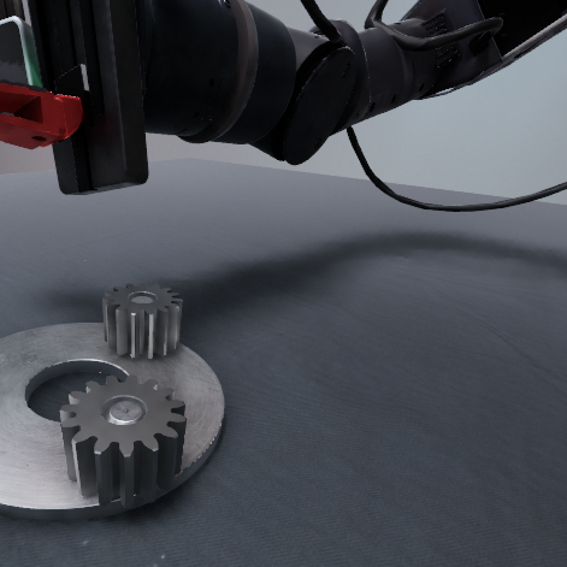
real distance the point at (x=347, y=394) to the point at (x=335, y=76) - 18.9 cm.
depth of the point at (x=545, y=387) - 26.2 cm.
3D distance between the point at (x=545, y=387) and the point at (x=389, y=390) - 9.4 cm.
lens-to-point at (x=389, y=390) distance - 22.3 cm.
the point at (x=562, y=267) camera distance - 53.2 cm.
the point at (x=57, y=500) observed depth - 9.3 cm.
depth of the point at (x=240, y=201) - 69.1 cm.
